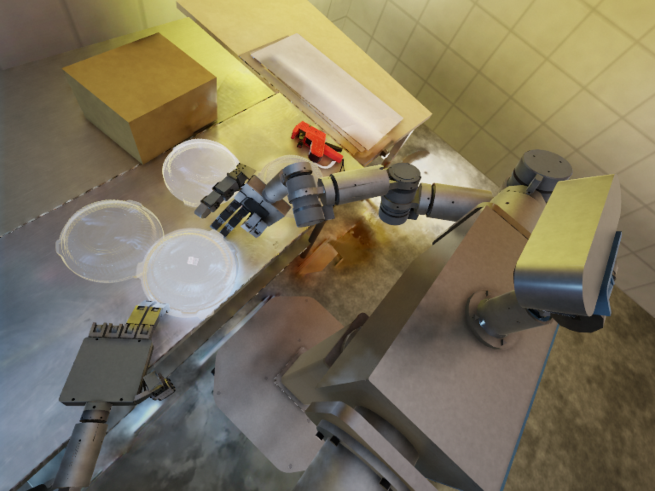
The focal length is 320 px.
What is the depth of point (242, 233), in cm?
100.2
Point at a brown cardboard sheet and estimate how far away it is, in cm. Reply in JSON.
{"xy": [327, 128], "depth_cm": 134.1}
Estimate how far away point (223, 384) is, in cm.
118.5
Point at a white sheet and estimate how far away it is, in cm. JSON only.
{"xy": [307, 75], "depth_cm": 143.5}
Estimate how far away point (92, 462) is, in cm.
53.3
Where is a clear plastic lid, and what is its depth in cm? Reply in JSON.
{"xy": [199, 261], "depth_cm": 82.8}
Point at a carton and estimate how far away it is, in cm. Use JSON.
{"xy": [118, 98], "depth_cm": 88.0}
